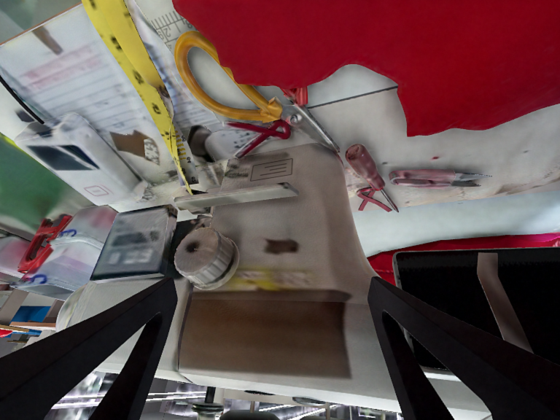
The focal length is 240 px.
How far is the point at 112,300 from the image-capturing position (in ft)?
0.703

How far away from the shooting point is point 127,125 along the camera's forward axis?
0.823 feet

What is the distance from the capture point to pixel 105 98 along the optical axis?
227 millimetres

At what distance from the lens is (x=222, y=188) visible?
25.5 centimetres

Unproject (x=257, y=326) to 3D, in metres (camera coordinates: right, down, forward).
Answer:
(-0.016, 0.080, 0.166)

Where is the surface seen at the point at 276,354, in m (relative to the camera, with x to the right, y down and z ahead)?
(-0.002, 0.092, 0.154)

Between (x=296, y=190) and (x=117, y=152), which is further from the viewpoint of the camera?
(x=117, y=152)

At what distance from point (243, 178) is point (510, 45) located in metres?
0.221

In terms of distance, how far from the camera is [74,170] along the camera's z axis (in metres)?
0.269

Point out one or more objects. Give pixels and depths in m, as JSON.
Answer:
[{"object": "white electronic gadget", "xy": [71, 142], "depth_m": 0.235}, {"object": "yellow tape measure", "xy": [135, 61], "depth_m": 0.186}, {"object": "ridged knob", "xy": [213, 257], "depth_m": 0.175}, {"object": "reddish tool handle", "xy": [363, 158], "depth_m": 0.236}, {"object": "long flat bar", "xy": [205, 201], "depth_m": 0.216}, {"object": "orange handled scissors", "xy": [187, 40], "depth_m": 0.172}]

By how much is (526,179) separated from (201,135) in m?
0.364

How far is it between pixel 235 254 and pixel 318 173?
0.344 ft

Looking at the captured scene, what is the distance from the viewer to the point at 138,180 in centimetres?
31.0

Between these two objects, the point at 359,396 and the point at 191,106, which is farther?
the point at 191,106

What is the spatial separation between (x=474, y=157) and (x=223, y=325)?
29.1 centimetres

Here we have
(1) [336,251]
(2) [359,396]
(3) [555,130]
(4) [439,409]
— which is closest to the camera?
(4) [439,409]

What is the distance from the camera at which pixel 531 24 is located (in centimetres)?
14.1

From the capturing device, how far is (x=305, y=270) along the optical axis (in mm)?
176
